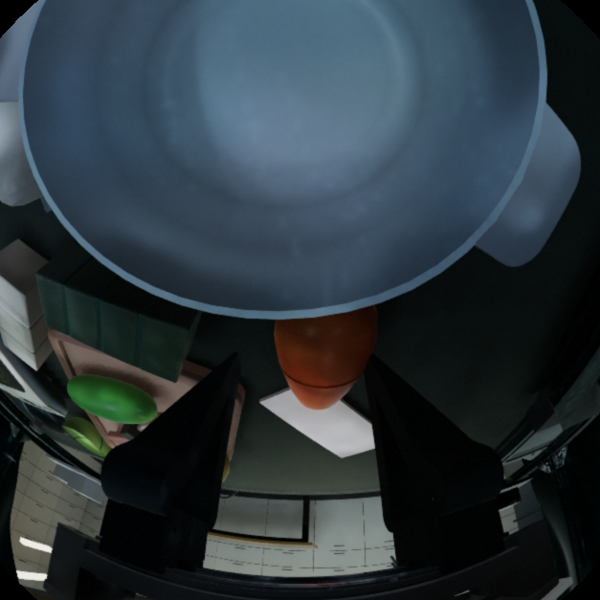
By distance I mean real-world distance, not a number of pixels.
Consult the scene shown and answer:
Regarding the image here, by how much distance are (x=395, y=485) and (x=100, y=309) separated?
0.452 ft

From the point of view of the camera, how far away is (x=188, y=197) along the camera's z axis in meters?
0.08

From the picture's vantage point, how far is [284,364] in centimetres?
11.0

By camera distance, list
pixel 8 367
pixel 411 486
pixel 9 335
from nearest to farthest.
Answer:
1. pixel 411 486
2. pixel 9 335
3. pixel 8 367

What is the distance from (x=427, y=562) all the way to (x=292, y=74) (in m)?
0.15

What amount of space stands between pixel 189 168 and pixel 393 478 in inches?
5.33

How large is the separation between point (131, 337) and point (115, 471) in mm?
65

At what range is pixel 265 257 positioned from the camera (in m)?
0.08

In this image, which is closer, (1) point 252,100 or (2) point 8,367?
(1) point 252,100

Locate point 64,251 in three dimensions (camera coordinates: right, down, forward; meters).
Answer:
(-0.120, -0.025, 0.102)

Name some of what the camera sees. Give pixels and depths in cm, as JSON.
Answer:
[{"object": "green cucumber", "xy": [110, 390], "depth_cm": 14.3}]

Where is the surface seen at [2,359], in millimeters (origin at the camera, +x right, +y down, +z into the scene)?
(-264, 52, 135)

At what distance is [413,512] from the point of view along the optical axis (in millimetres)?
75

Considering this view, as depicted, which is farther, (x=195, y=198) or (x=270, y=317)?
(x=195, y=198)

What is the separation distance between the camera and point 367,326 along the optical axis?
0.312 feet

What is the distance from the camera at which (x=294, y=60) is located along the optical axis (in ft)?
0.21

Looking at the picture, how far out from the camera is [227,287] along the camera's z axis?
6.7 cm

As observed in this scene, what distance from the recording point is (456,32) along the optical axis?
0.132ft
